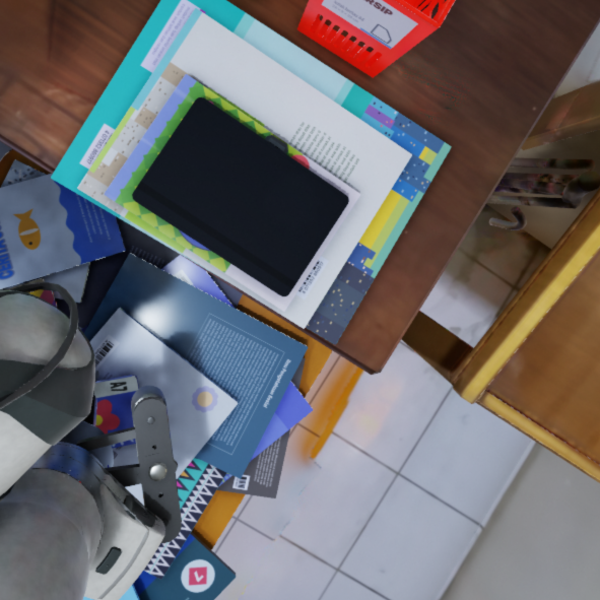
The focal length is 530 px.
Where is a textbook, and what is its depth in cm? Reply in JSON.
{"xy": [325, 314], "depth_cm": 44.5}
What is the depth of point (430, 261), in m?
0.46
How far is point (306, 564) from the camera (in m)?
1.38
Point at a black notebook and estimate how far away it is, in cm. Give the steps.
Location: (258, 226)
Edge pixels: (165, 143), (321, 244)
Size in the image = √((321 − 165)² + (244 − 143)²) = 186 px
Physical size ≈ 14.1 cm
Distance = focal length × physical size / size in the image = 530 × 14.1 / 186 = 40.2 cm
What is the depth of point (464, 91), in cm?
46.5
